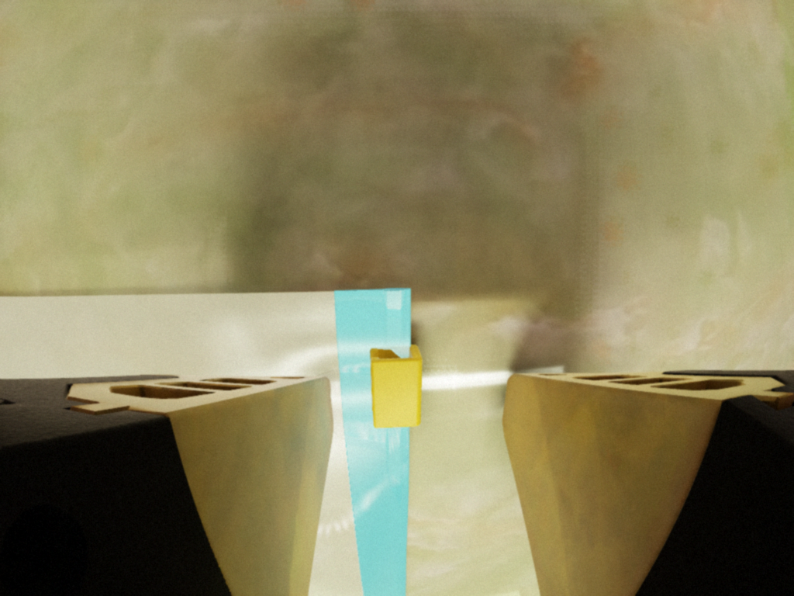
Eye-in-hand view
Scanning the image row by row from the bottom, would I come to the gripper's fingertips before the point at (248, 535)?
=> No
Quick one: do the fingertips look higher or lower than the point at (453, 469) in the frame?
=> Higher
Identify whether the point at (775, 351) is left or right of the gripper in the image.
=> Right
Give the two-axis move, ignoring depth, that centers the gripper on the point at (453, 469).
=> 0.01 m to the right; 0.02 m down
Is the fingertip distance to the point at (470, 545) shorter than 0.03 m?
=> No
